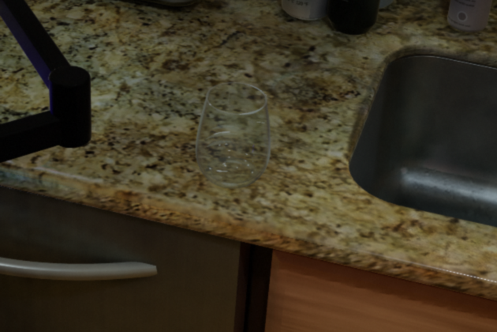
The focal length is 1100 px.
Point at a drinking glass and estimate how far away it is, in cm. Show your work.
Pixel: (237, 155)
Endpoints: (233, 82), (233, 188)
Span in pixels = 188 - 82 = 106 px
Actual span ~ 11.8 cm
Distance = focal length * actual span / span in pixels = 1100 * 11.8 / 106 = 122.5 cm
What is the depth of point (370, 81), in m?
1.46
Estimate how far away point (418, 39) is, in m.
1.57
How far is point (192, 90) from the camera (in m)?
1.40
